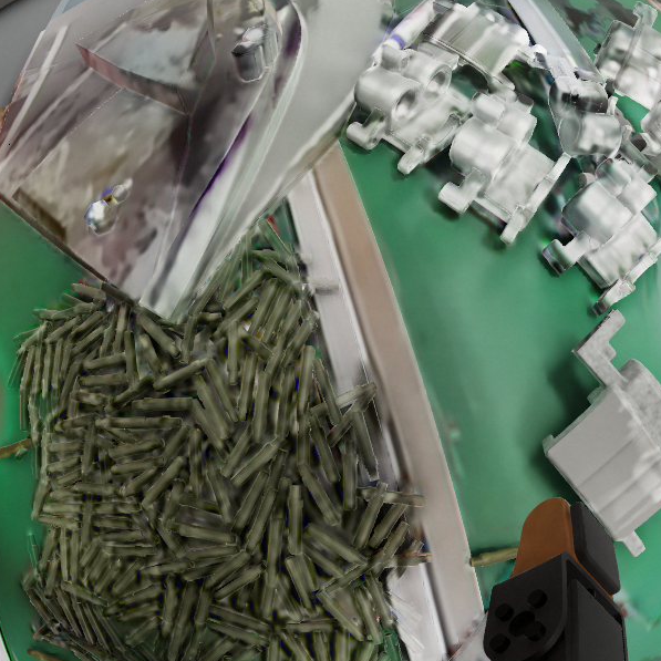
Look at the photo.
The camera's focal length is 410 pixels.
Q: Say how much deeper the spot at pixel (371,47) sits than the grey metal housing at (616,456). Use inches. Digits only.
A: 4.7
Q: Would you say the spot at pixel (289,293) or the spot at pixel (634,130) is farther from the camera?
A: spot at pixel (634,130)
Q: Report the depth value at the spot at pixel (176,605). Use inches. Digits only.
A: 6.2
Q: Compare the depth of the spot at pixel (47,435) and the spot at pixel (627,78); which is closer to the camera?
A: spot at pixel (47,435)
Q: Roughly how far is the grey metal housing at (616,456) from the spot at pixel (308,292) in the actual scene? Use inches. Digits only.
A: 6.5
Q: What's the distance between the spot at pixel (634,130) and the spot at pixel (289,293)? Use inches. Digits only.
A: 12.7
